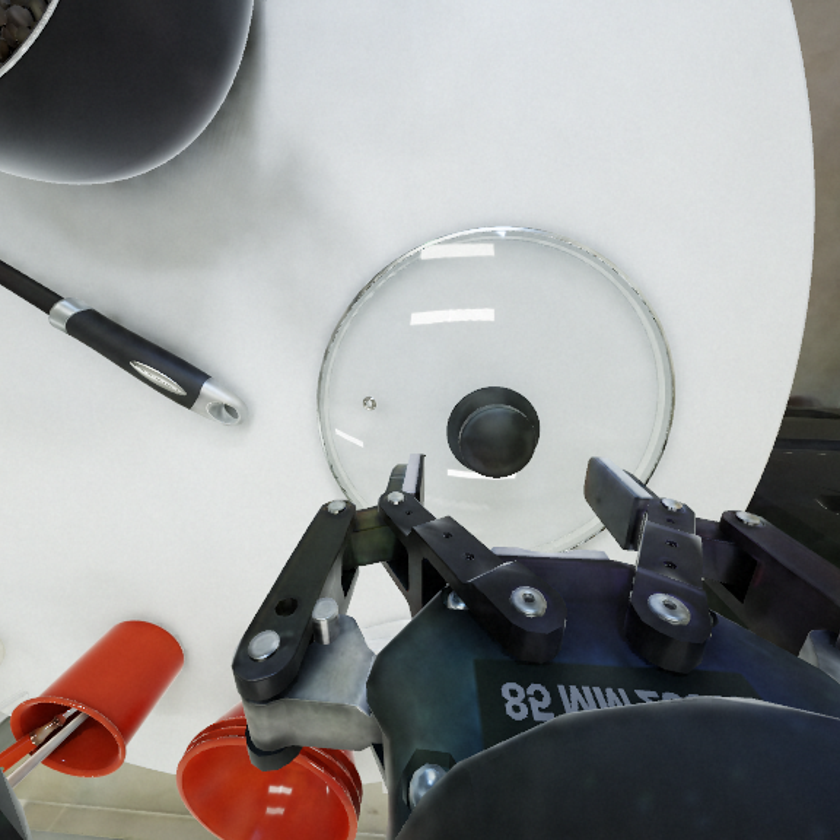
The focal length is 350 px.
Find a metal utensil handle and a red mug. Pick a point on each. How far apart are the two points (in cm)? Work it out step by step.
Metal utensil handle: at (29, 763), depth ≈ 28.3 cm
Red mug: at (123, 700), depth ≈ 28.8 cm
Gap across the image ≈ 8.5 cm
Depth gap = 28.8 - 28.3 = 0.5 cm
Straight-line distance = √(gap across the image² + depth gap²) = √(8.5² + 0.5²) = 8.5 cm
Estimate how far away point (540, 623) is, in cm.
6.3
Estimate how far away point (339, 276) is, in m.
0.237
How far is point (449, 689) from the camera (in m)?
0.061
